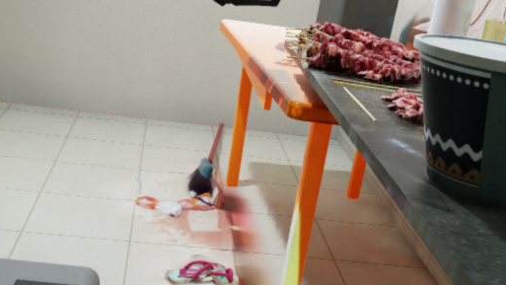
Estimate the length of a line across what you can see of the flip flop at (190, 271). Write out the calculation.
Real span ≈ 18.9 cm
Endpoints: (167, 274), (224, 267)
Span in the image = √((224 - 167)² + (274 - 267)²) = 57 px
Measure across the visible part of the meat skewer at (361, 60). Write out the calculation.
Real span ≈ 18.4 cm
Endpoints: (326, 49), (409, 75)
Span in the image = √((409 - 326)² + (75 - 49)²) = 87 px
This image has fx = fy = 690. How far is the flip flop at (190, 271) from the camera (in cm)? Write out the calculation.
Depth = focal length · real span / span in the image = 690 · 18.9 / 57 = 228.8 cm
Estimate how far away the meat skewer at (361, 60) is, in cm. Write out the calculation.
Depth = focal length · real span / span in the image = 690 · 18.4 / 87 = 145.9 cm
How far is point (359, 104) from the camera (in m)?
1.253
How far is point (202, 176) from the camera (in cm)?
287.2
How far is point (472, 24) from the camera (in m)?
2.285
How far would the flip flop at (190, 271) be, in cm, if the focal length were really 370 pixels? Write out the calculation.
Depth = focal length · real span / span in the image = 370 · 18.9 / 57 = 122.7 cm
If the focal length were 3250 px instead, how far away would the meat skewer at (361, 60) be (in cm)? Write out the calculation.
Depth = focal length · real span / span in the image = 3250 · 18.4 / 87 = 687.4 cm
